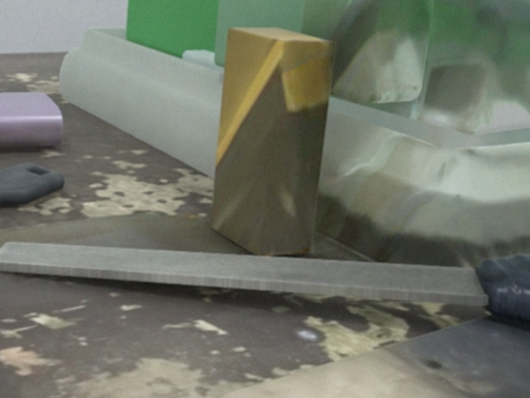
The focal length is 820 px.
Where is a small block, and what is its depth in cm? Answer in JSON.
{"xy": [277, 180], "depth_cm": 29.3}
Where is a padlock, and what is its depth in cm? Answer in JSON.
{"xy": [1, 111], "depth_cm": 40.4}
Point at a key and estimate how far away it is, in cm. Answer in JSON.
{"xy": [30, 181], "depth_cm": 34.1}
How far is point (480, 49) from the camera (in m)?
0.282
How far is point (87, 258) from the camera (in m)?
0.274
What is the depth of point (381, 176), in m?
0.302
